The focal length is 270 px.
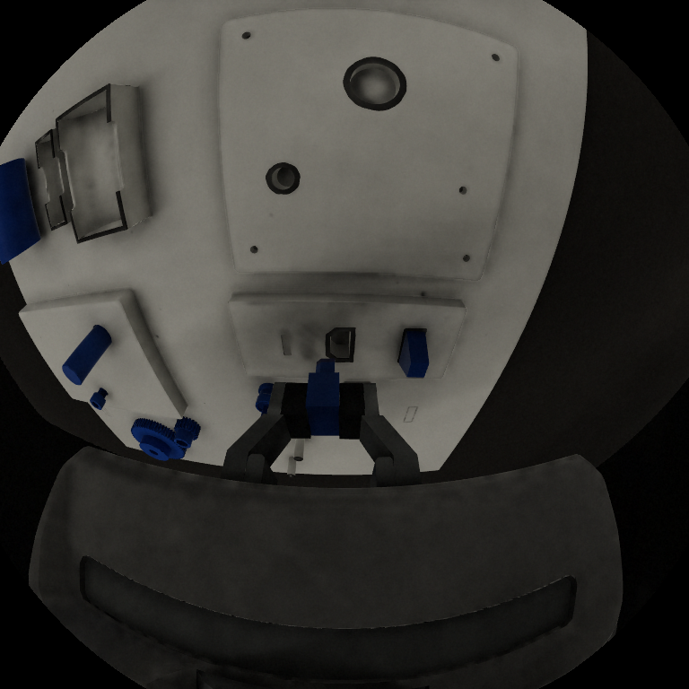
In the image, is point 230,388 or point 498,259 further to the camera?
point 230,388

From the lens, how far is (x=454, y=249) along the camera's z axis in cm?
10.5

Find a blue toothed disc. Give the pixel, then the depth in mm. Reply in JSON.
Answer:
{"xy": [160, 449], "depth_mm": 205}

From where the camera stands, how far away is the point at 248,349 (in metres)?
0.139

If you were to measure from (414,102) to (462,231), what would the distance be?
55 mm

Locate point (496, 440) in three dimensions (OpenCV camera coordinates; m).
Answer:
(0.163, 0.103, 0.249)

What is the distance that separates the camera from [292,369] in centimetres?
14.9

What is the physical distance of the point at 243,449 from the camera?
0.266 ft

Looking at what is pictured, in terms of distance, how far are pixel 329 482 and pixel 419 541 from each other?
0.900 ft

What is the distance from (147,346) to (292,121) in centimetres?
14.5

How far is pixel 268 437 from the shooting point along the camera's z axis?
0.292ft

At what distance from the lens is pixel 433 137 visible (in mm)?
75

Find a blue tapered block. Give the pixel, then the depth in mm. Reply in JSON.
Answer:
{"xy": [417, 362], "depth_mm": 123}

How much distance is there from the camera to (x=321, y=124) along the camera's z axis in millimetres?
73

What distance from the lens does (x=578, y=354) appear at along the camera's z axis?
0.557 feet

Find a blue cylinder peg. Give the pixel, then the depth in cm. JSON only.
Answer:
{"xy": [79, 369], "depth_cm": 9.9}

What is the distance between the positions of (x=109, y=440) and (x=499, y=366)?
1.531 ft

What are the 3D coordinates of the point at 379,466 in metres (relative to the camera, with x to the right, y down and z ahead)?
(0.011, 0.037, 0.077)

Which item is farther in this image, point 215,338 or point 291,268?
point 215,338

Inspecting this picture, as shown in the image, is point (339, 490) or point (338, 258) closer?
point (339, 490)
